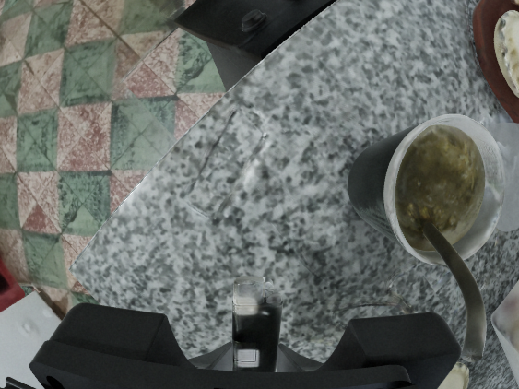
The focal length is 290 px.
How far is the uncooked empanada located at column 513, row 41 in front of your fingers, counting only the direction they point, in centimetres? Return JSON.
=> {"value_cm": 8.8}
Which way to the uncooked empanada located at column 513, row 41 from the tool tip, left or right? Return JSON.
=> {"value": "right"}
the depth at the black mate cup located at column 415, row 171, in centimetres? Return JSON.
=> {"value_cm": 13.1}
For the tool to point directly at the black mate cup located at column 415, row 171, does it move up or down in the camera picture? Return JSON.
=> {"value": "up"}
